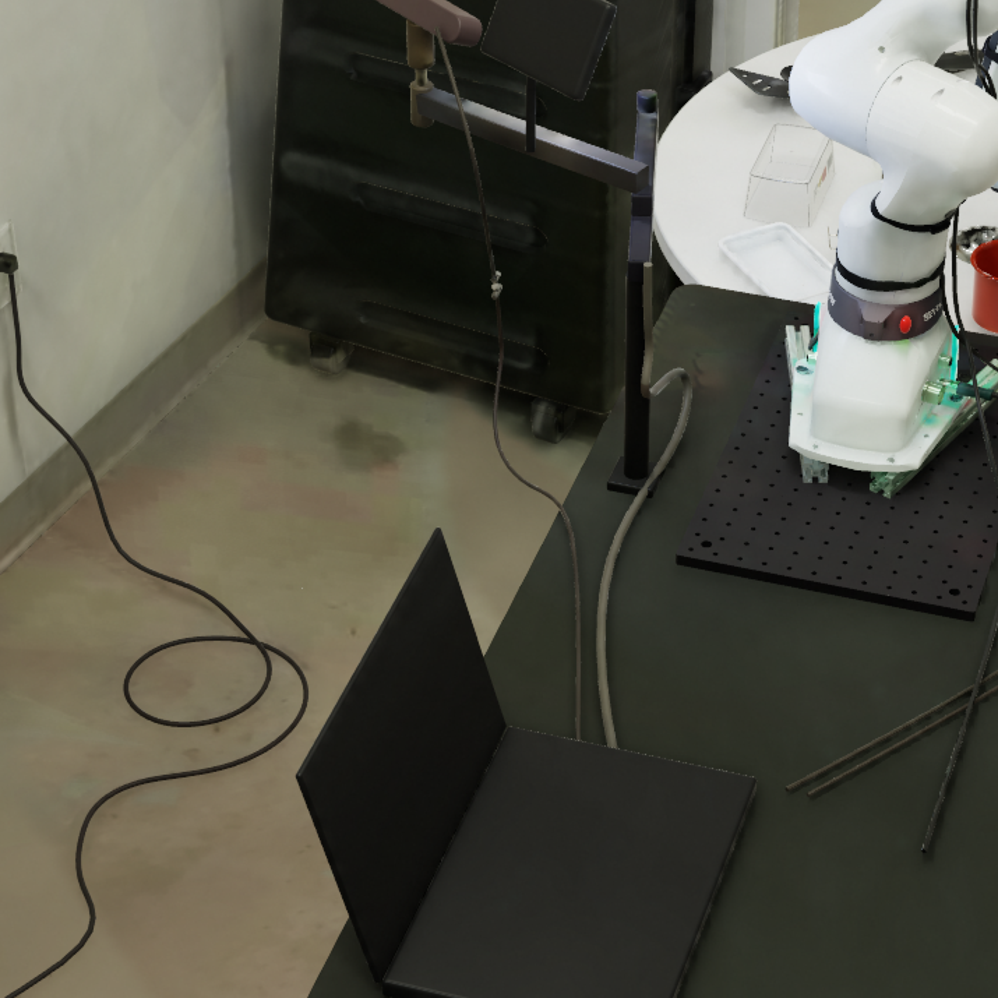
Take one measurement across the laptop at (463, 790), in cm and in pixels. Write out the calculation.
Real span ≈ 38.2 cm
Edges: (329, 715), (703, 927)
Span in pixels = √((703 - 329)² + (927 - 715)²) = 430 px
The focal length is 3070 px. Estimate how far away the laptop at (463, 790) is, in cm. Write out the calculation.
Depth = focal length · real span / span in pixels = 3070 · 38.2 / 430 = 272.7 cm
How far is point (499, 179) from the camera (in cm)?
443.4
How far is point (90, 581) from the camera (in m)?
4.366
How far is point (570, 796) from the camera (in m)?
2.772
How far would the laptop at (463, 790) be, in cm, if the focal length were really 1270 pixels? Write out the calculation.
Depth = focal length · real span / span in pixels = 1270 · 38.2 / 430 = 112.8 cm
